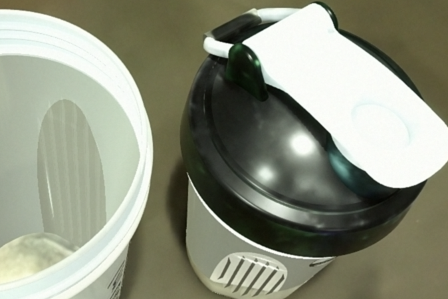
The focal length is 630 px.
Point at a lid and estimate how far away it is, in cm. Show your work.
Pixel: (266, 108)
Opposite edges: (207, 56), (402, 219)
Apparent span = sqrt((402 - 207)^2 + (219 - 56)^2) = 254 px
Physical span ≈ 9.2 cm
Distance from the camera = focal length * physical span / apparent span = 630 * 9.2 / 254 = 22.8 cm
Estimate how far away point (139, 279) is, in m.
0.341
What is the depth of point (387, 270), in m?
0.353
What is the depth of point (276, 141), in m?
0.217
